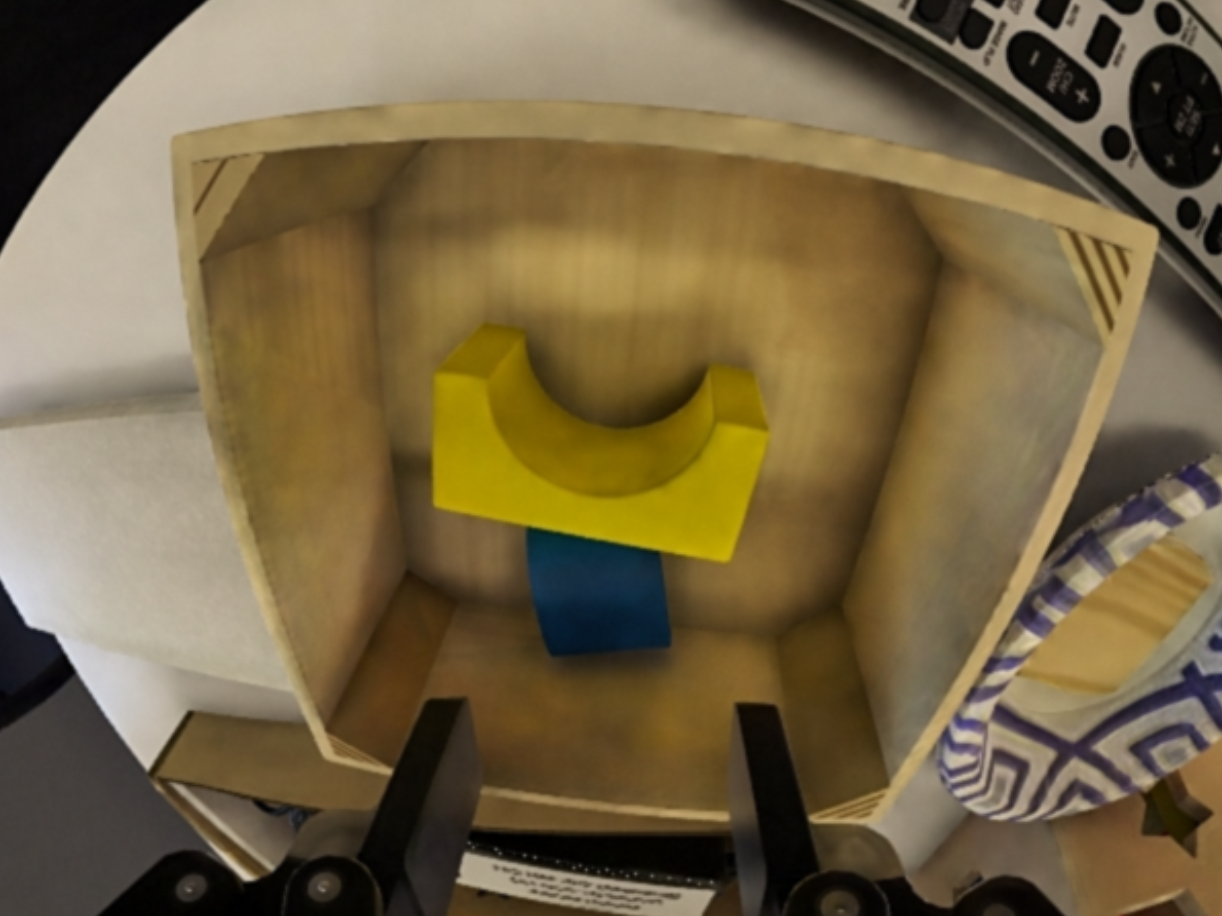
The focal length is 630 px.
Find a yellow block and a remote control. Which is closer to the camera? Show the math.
Yellow block: at (586, 493), depth ≈ 11.6 cm
Remote control: at (1175, 134), depth ≈ 7.9 cm
Depths: 7.9 < 11.6
Closer: remote control
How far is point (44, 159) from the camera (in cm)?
72.9
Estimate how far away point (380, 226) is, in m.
0.121
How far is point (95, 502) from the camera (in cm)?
15.4
